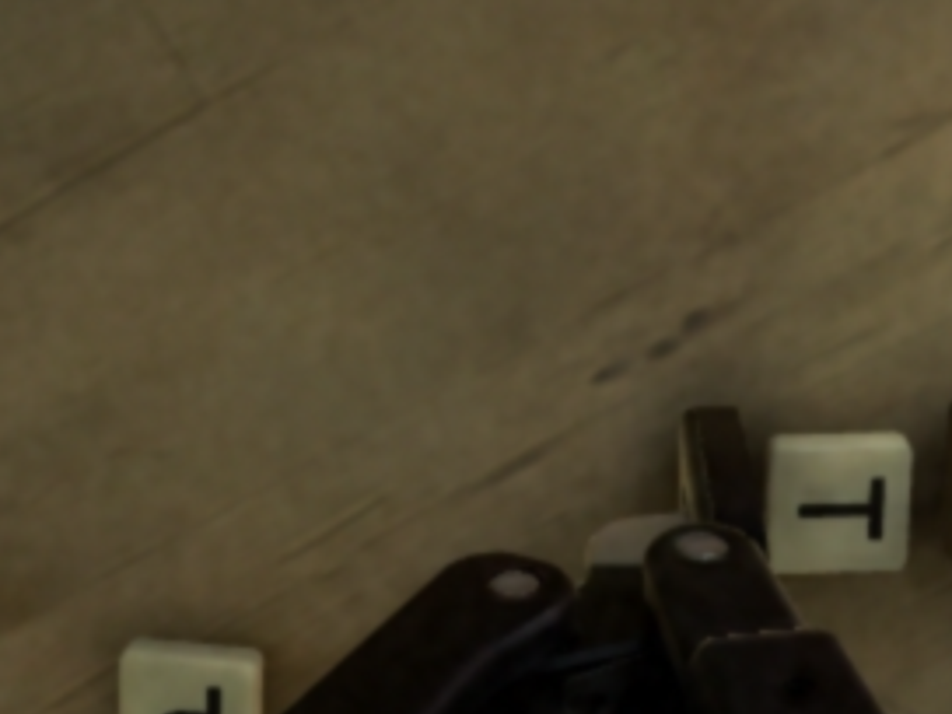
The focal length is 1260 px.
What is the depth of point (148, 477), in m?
0.17
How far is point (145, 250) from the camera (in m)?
0.16
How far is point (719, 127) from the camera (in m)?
0.16
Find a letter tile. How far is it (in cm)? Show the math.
Pixel: (855, 502)
Edge pixels: (767, 502), (909, 502)
Apparent span = 909 - 767 = 142 px
Physical span ~ 1.9 cm
Depth = focal length * physical span / apparent span = 1260 * 1.9 / 142 = 16.9 cm
